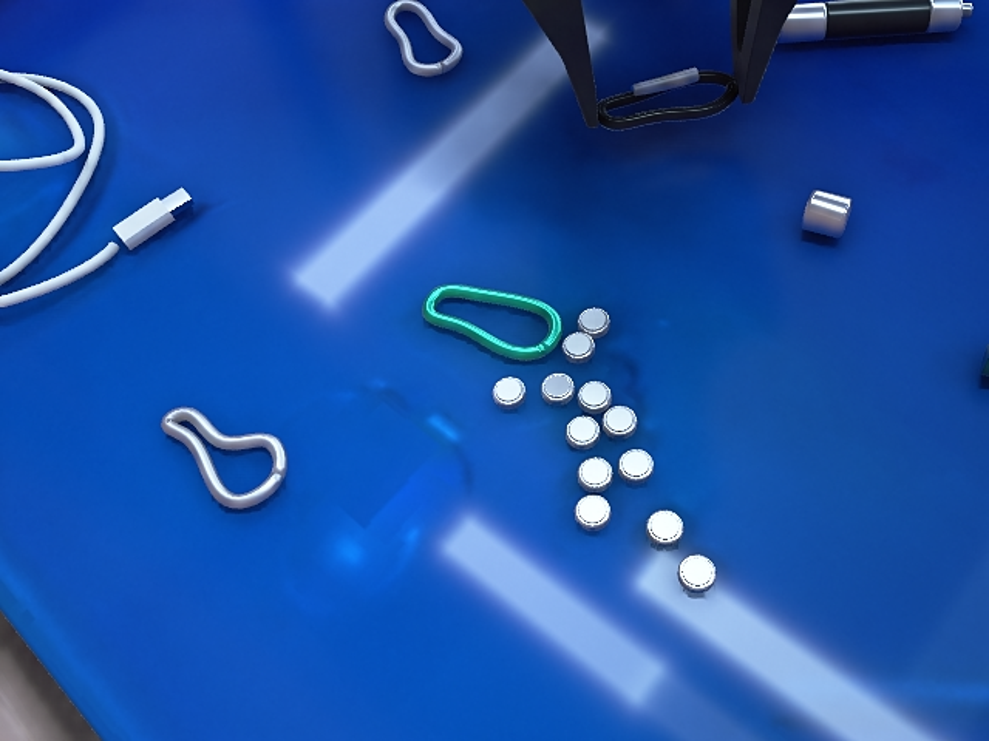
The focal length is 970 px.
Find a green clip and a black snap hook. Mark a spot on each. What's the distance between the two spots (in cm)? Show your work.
Green clip: pixel (439, 295), depth ≈ 29.9 cm
Black snap hook: pixel (693, 77), depth ≈ 30.7 cm
Gap in the image plane ≈ 10.6 cm
Depth gap = 30.7 − 29.9 = 0.8 cm
Straight-line distance = √(gap in the image plane² + depth gap²) = √(10.6² + 0.8²) = 10.6 cm
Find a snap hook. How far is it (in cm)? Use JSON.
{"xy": [421, 8], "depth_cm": 36.7}
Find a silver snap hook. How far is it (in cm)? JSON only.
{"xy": [269, 440], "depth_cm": 28.0}
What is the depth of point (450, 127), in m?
0.340
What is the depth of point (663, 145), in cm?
32.2
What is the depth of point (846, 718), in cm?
22.5
